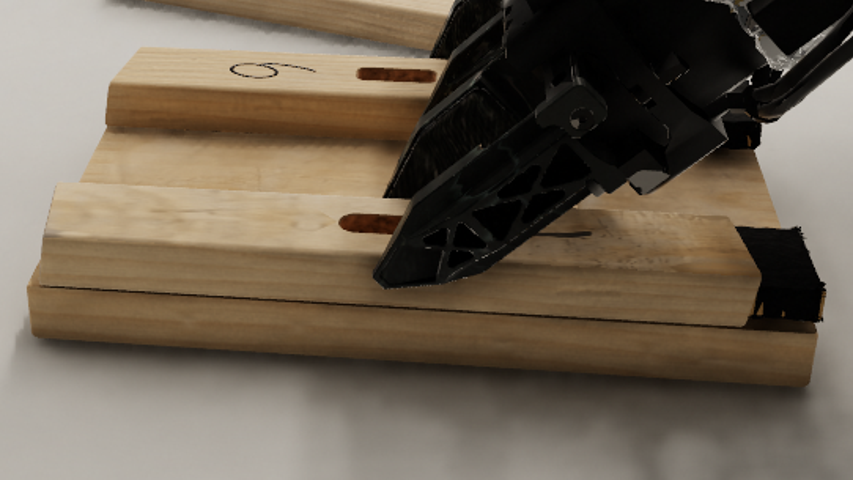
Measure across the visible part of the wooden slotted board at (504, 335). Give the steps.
Physical size ~ 23.5 cm
Edge pixels: (28, 298), (813, 360)
Size in the image = sqrt((813 - 28)**2 + (360 - 298)**2) = 787 px
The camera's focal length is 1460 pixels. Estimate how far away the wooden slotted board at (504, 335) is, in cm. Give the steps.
Depth = focal length * physical size / size in the image = 1460 * 23.5 / 787 = 43.6 cm
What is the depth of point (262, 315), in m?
0.442
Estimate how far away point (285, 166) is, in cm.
51.4
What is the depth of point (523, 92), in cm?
44.5
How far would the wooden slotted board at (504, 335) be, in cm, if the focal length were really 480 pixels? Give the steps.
Depth = focal length * physical size / size in the image = 480 * 23.5 / 787 = 14.3 cm
